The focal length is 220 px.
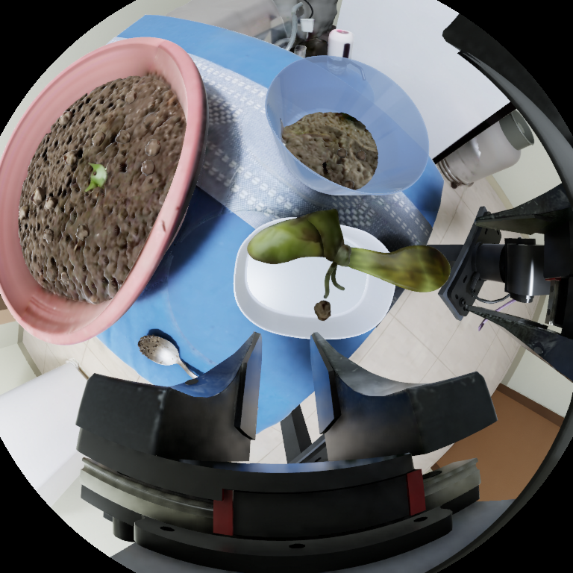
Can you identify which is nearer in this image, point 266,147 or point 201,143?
point 201,143

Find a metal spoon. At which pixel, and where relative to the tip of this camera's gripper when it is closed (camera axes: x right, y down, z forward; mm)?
(157,354), offset (-169, 61, 111)

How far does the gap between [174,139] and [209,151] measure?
3.73 inches

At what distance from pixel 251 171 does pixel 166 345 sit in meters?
0.240

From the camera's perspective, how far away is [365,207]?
262 mm

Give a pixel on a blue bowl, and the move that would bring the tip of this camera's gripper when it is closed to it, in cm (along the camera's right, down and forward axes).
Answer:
(381, 126), offset (12.2, -23.2, 7.6)

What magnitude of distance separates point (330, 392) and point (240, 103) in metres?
0.327

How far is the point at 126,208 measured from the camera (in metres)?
0.154

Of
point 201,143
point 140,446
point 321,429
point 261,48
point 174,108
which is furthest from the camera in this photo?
point 261,48

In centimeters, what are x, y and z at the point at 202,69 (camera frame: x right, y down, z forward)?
(-12.5, -32.2, 20.1)

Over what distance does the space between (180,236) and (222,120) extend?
0.161m

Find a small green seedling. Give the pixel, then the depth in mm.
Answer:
[95, 182], 139 mm

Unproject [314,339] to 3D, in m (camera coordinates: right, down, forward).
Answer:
(0.016, 0.030, 0.126)

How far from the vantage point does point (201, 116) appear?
112mm

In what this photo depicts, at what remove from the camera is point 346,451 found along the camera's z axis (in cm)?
6.3

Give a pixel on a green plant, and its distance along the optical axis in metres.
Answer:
(430, 273), 0.185 metres

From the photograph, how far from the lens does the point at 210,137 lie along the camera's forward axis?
0.225 metres

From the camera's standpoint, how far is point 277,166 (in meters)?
0.242

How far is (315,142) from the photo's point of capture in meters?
0.232

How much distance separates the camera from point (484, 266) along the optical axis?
10.07 inches

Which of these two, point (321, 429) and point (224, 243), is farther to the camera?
point (224, 243)
